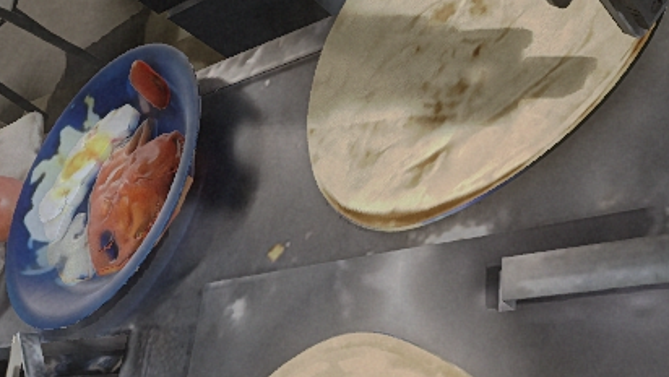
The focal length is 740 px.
range to the blue plate located at (26, 293): 24 in.
distance from camera to the spot at pixel (320, 98): 19 in.
d(the spot at pixel (241, 231), the reddish-orange food located at (101, 223)): 6 in.
distance from the spot at pixel (268, 47) to the blue plate located at (26, 293): 11 in.
